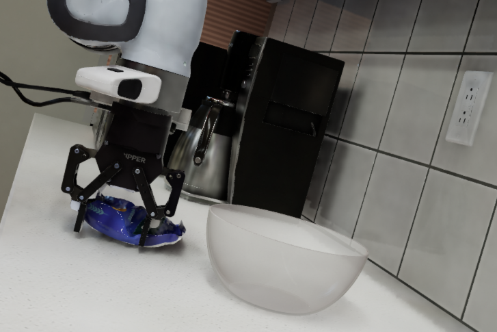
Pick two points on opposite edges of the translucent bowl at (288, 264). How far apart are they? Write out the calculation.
Real size: about 17.3 cm
Opposite edges: (206, 242), (352, 284)
Apparent size = sqrt((352 - 206)^2 + (284 - 242)^2) = 152 px
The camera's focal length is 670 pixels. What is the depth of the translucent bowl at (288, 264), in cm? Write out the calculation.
Depth = focal length * real size / apparent size = 670 * 17.3 / 152 = 76.3 cm
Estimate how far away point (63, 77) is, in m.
2.205
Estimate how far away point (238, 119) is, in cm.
136.2
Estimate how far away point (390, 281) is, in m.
1.129
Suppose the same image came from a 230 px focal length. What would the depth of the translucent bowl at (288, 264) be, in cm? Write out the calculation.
Depth = focal length * real size / apparent size = 230 * 17.3 / 152 = 26.2 cm
